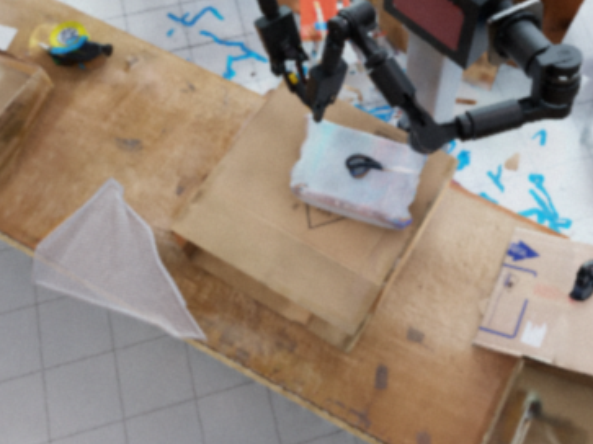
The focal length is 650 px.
> Give an estimate of the distance between the large brown cardboard box located at 270,230 and the flat cardboard located at 530,324. Answer in m.
The real-world distance between the large brown cardboard box located at 270,230 and the flat cardboard located at 530,324 is approximately 0.81 metres.
> Taking 0.6 metres as the threshold, is pixel 412,144 beyond it from the camera? (Y/N)
Y.
> How far away does the flat cardboard located at 530,324 sit from the point where this was shot? Answer in m.
The flat cardboard located at 530,324 has a depth from the camera of 1.85 metres.
> What is the distance between the camera and the large brown cardboard box located at 270,230? Answer in m.
The large brown cardboard box located at 270,230 sits 1.79 metres from the camera.
